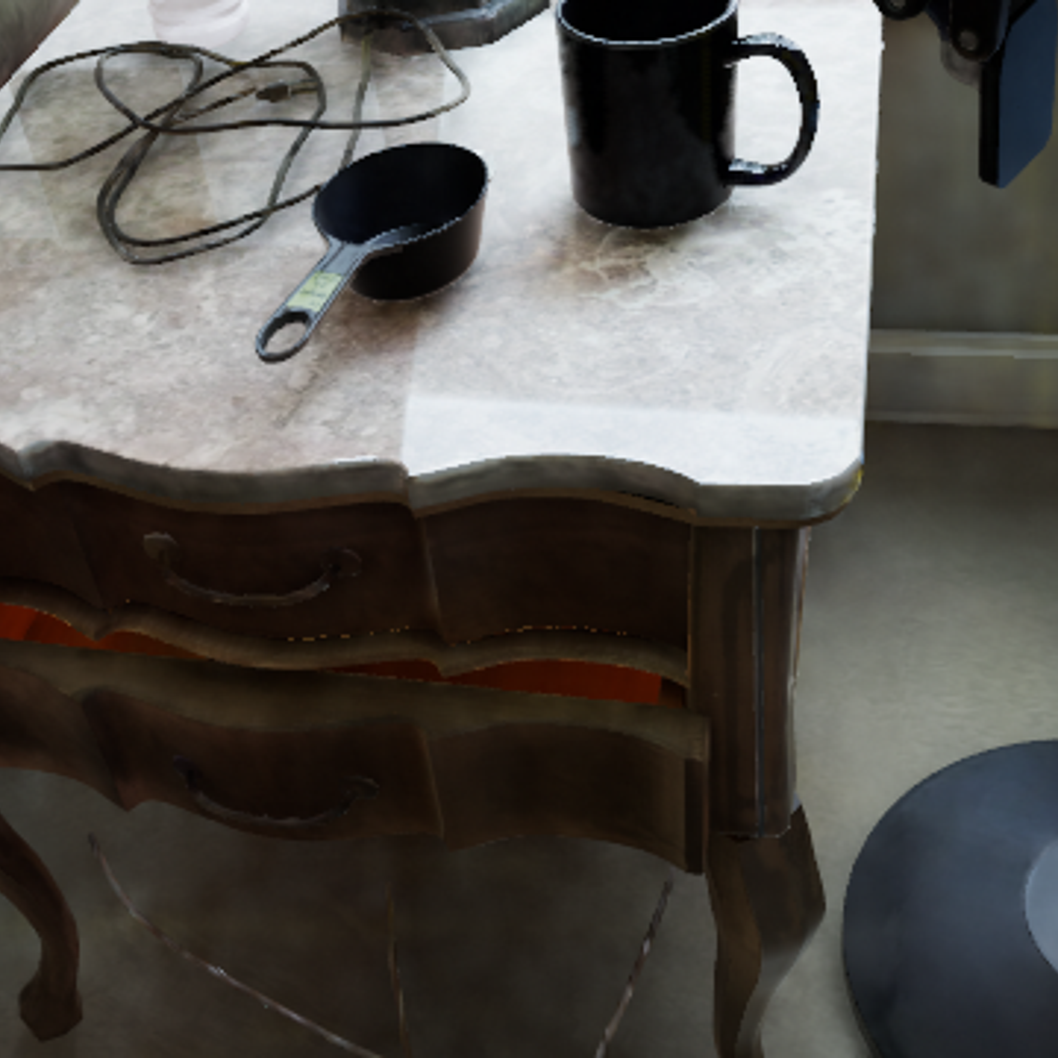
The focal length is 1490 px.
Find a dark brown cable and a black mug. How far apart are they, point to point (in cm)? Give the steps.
Dark brown cable: pixel (189, 92), depth: about 85.9 cm
Black mug: pixel (639, 80), depth: about 66.4 cm
Gap in the image plane: about 23.1 cm
Depth gap = 85.9 - 66.4 = 19.5 cm
Straight-line distance = sqrt(gap in the image plane^2 + depth gap^2) = sqrt(23.1^2 + 19.5^2) = 30.2 cm
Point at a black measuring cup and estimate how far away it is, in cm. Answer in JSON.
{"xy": [412, 230], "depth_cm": 74.6}
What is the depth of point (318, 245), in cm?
75.3
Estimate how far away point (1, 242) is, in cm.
80.2
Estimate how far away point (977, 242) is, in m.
1.285
